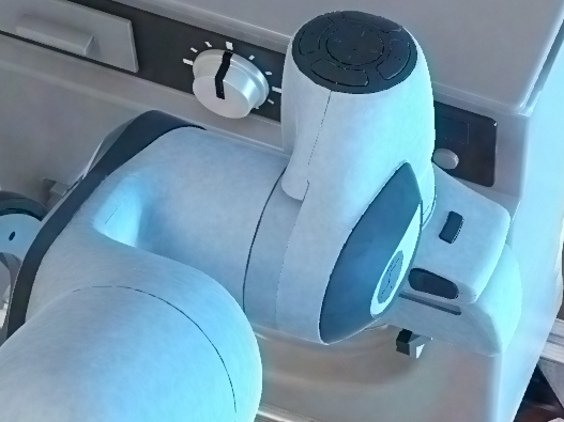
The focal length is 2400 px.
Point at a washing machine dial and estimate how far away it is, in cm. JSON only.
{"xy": [220, 82], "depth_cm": 149.3}
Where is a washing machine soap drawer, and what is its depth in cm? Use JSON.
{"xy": [84, 38], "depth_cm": 152.1}
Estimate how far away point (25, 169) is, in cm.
167.2
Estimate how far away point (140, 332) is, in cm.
105.2
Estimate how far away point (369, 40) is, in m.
1.32
